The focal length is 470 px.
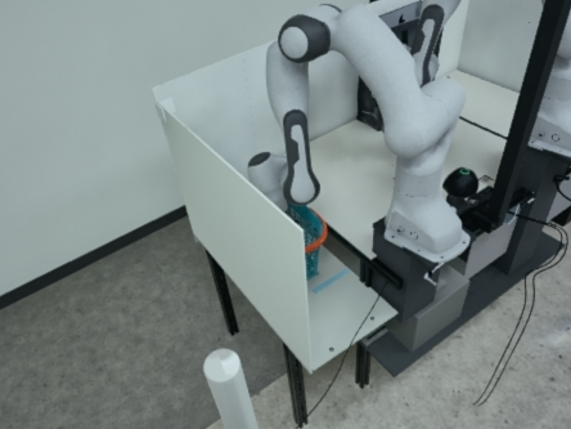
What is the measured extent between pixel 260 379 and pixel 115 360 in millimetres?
683

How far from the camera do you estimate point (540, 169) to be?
149.2 centimetres

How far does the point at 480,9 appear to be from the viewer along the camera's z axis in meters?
1.959

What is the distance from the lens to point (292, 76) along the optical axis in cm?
115.0

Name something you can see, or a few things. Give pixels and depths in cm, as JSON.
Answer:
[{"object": "round black barcode scanner", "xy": [459, 181], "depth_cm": 139.8}]

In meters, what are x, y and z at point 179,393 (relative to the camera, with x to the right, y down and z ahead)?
(-0.452, 0.757, 1.972)

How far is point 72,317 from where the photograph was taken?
7.552 feet

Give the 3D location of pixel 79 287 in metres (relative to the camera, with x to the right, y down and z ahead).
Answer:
(-1.105, 0.390, 2.443)

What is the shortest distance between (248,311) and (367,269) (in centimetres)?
96.4

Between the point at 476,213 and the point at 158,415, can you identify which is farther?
the point at 158,415

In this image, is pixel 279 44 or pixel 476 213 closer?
pixel 279 44

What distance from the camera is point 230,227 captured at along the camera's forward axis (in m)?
1.314

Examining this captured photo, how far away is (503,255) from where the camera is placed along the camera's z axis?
5.853ft

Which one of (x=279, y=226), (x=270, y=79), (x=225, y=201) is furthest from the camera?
(x=225, y=201)

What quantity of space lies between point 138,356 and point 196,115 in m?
1.219

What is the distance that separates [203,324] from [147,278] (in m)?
0.454

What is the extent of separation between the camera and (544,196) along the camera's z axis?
5.238ft

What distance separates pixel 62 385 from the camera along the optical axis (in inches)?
79.95
